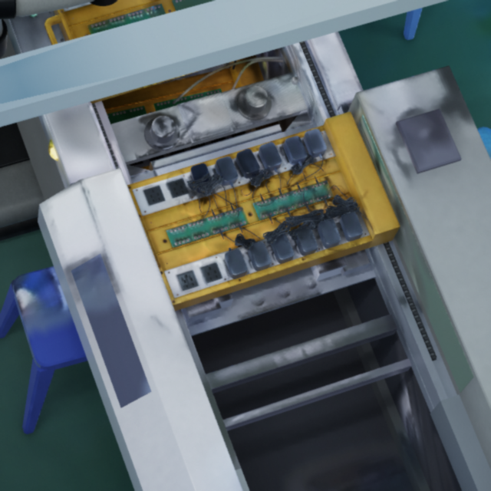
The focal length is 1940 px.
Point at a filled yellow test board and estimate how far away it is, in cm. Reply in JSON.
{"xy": [244, 192], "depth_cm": 444.4}
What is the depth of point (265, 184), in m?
4.447
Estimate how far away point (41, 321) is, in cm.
461.8
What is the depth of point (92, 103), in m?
4.517
